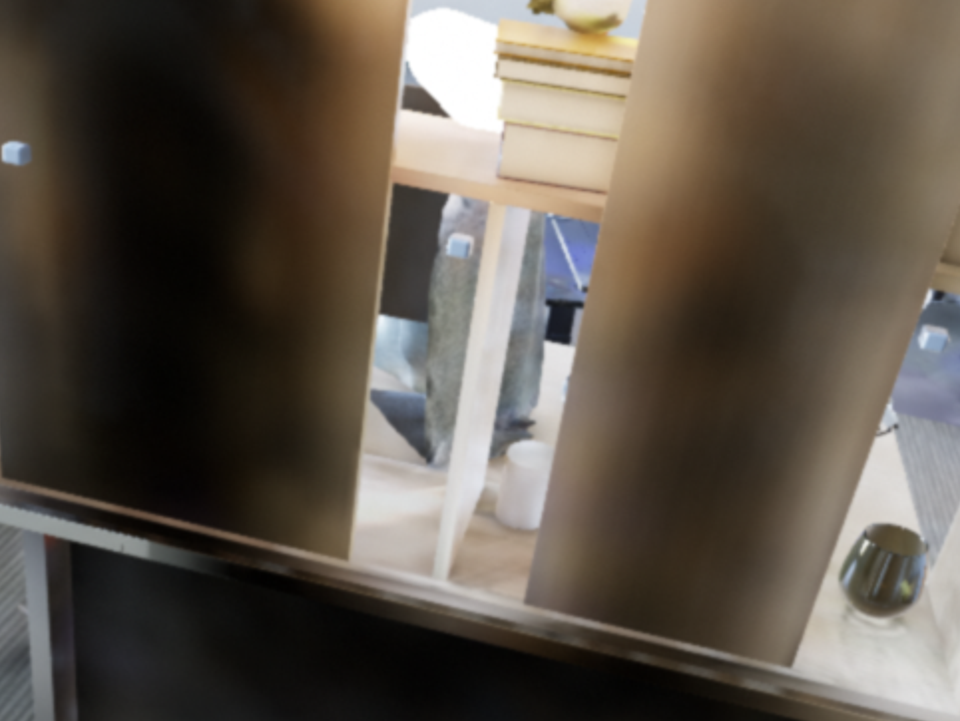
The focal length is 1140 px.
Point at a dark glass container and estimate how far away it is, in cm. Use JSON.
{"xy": [879, 562], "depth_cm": 133.0}
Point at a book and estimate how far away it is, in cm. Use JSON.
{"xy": [574, 44], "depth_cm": 109.0}
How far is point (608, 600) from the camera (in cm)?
128.5
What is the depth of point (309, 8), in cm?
105.1
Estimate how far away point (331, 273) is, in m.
1.171
